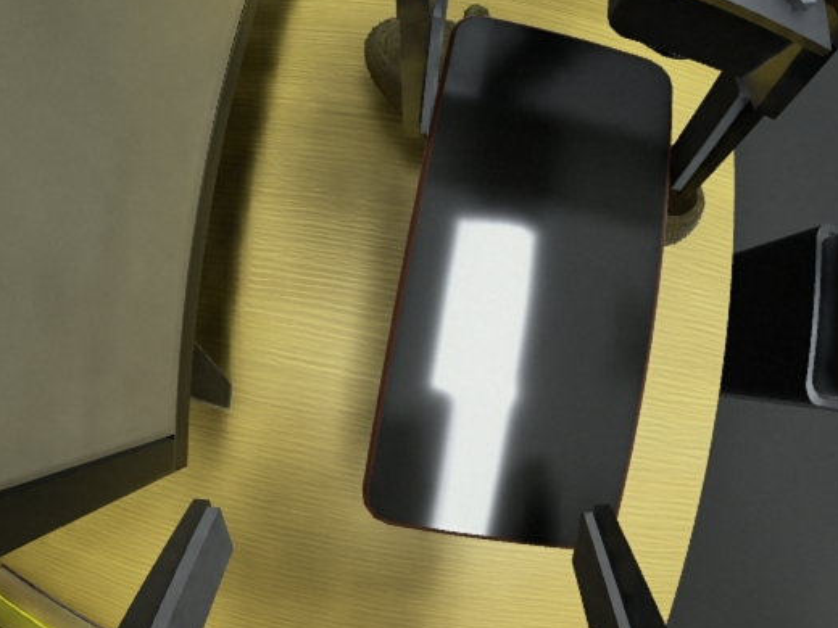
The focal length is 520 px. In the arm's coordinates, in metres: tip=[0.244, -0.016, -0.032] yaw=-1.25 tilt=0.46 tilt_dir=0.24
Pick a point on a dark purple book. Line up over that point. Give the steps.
Dark purple book: pixel (70, 620)
Spot straight below the gripper: (400, 505)
Gap right in the picture ≈ -0.286 m
Gap up in the picture ≈ -0.180 m
Picture right, in the arm's axes = (cos(yaw), sin(yaw)) = (cos(-1.25), sin(-1.25)) = (0.315, -0.949)
Picture up, in the arm's axes = (-sin(yaw), cos(yaw)) = (0.949, 0.315)
Move = gap right · picture right + gap up · picture up = -0.286 · (0.315, -0.949) + (-0.180) · (0.949, 0.315) = (-0.261, 0.215) m
Goal = tip + move = (0.244, -0.016) + (-0.261, 0.215) = (-0.017, 0.199) m
Length of the move = √((-0.261)² + 0.215²) = 0.338 m
Lined up before moving (within 0.02 m)? 0.338 ≥ 0.02, so no
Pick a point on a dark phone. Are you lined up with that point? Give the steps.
Dark phone: pixel (561, 395)
Spot straight below the gripper: (400, 505)
Gap right in the picture ≈ 0.044 m
Gap up in the picture ≈ 0.030 m
Picture right, in the arm's axes = (cos(yaw), sin(yaw)) = (cos(-1.25), sin(-1.25)) = (0.315, -0.949)
Picture up, in the arm's axes = (-sin(yaw), cos(yaw)) = (0.949, 0.315)
Move = gap right · picture right + gap up · picture up = 0.044 · (0.315, -0.949) + 0.030 · (0.949, 0.315) = (0.042, -0.032) m
Goal = tip + move = (0.244, -0.016) + (0.042, -0.032) = (0.286, -0.048) m
Length of the move = √(0.042² + (-0.032)²) = 0.053 m
Lined up (within 0.02 m)? 0.053 ≥ 0.02, so no
